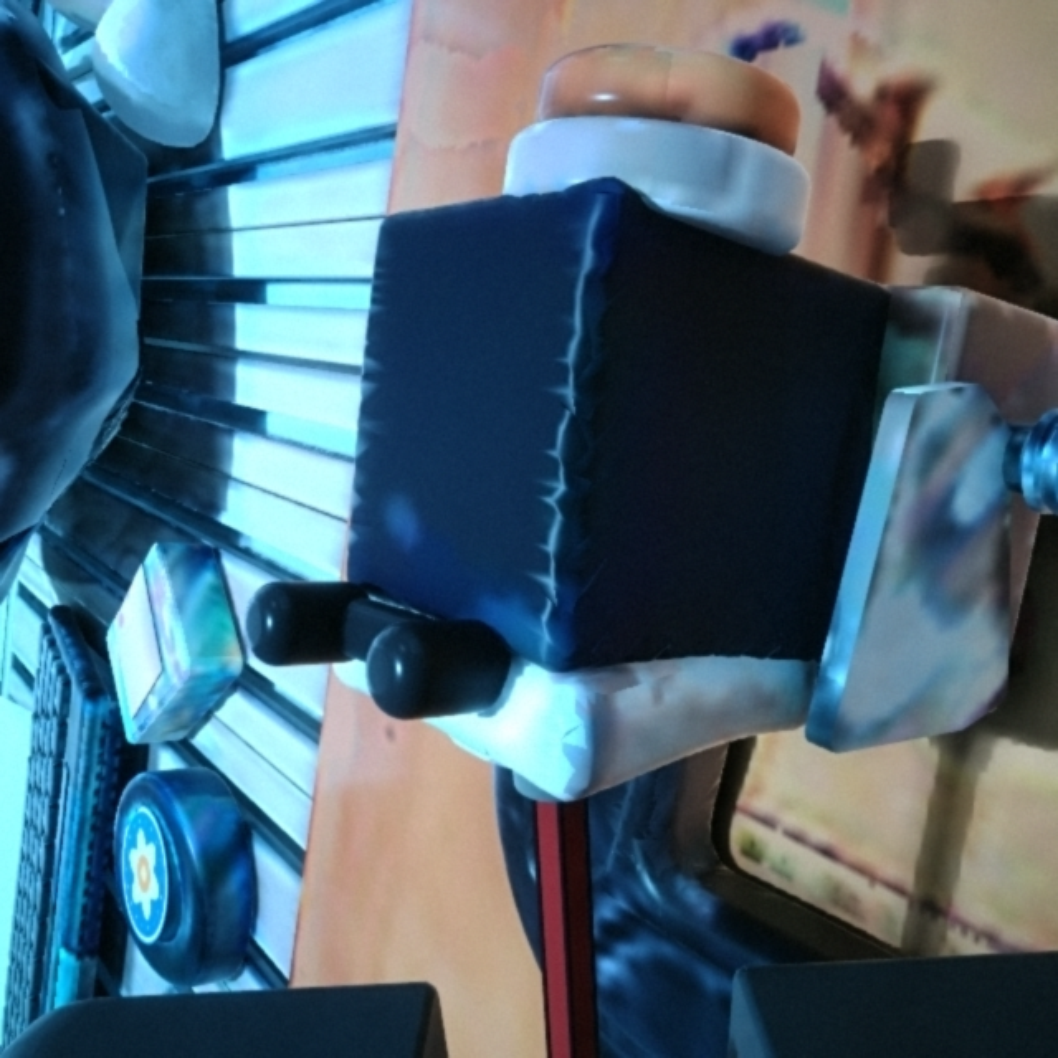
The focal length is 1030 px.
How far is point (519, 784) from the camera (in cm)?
11.7
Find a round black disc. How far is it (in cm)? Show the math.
Location: (192, 812)
Opposite edges: (168, 768), (199, 985)
Span in pixels = sqrt((199 - 168)^2 + (985 - 768)^2) = 219 px
True span ≈ 7.4 cm
Depth = focal length * true span / span in pixels = 1030 * 7.4 / 219 = 34.8 cm
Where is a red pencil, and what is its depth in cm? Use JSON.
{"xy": [569, 1034], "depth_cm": 12.4}
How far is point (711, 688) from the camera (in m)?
0.112
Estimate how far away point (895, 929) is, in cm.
16.4
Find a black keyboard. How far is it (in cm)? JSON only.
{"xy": [88, 769], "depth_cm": 42.8}
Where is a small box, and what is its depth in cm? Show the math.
Location: (176, 592)
Opposite edges: (153, 545), (190, 728)
Span in pixels = sqrt((190 - 153)^2 + (728 - 545)^2) = 187 px
True span ≈ 7.2 cm
Depth = focal length * true span / span in pixels = 1030 * 7.2 / 187 = 39.7 cm
